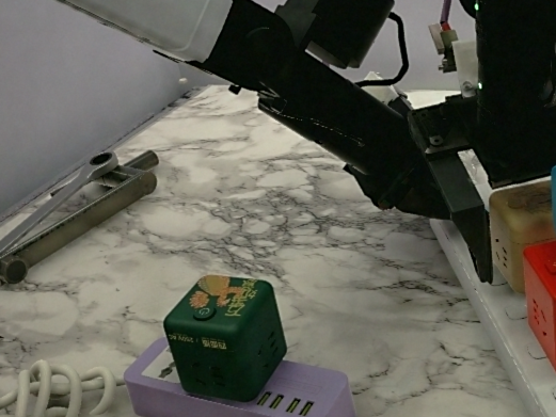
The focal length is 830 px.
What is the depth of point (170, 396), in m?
0.549
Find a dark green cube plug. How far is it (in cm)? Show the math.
Pixel: (231, 332)
Endpoints: (210, 275), (240, 401)
Size in the image = √((240 - 210)² + (401 - 275)²) = 130 px
Physical size ≈ 8.5 cm
Distance from the camera = focal length × physical size / size in the image = 830 × 8.5 / 130 = 54.3 cm
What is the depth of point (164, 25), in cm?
52.3
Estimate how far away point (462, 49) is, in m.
0.613
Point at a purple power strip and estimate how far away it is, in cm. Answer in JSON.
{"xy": [319, 406], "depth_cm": 51.1}
